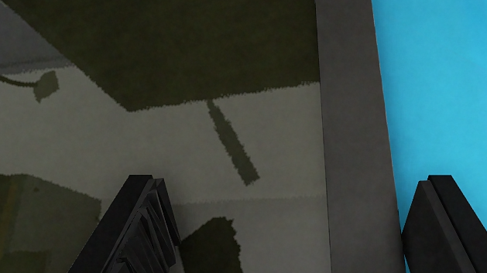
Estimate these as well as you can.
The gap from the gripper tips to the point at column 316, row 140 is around 3.3 centimetres.
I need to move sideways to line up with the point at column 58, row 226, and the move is 9.2 centimetres left.
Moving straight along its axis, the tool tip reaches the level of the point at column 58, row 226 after 1.5 centimetres.
